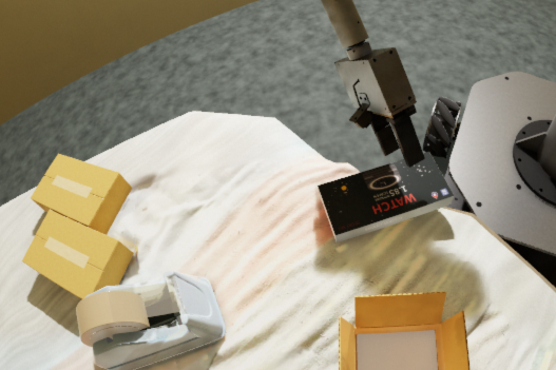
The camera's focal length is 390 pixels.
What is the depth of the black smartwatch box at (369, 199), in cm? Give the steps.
True size ≈ 20.1 cm
Edges: (326, 214), (442, 175)
Size in the image = sqrt((442 - 326)^2 + (214 - 175)^2) = 122 px
Depth = focal length * true size / size in the image = 390 * 20.1 / 122 = 64.3 cm
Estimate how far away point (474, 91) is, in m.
0.938
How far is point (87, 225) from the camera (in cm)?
58.0
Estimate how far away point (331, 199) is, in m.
0.605
